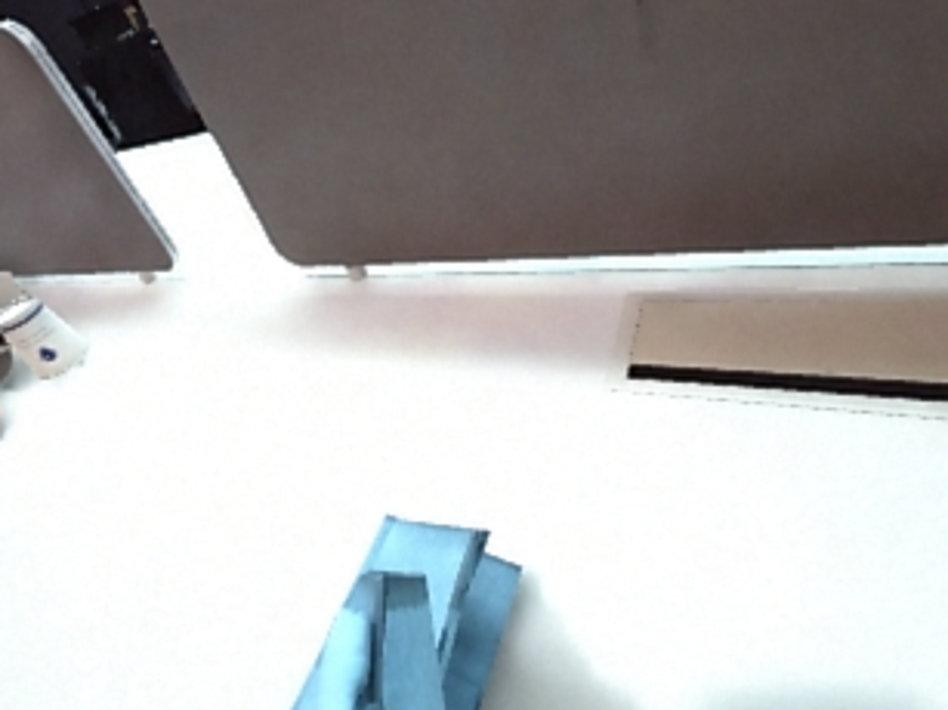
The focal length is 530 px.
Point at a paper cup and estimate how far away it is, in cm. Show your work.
Position in the image: (44, 331)
Endpoints: (9, 305), (70, 366)
Span in pixels = √((70 - 9)² + (366 - 305)²) = 86 px
Real span ≈ 10.6 cm
Depth = focal length · real span / span in pixels = 530 · 10.6 / 86 = 65.3 cm
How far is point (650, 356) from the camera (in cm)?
40.0
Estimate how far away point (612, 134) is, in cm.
39.4
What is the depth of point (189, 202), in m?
1.061
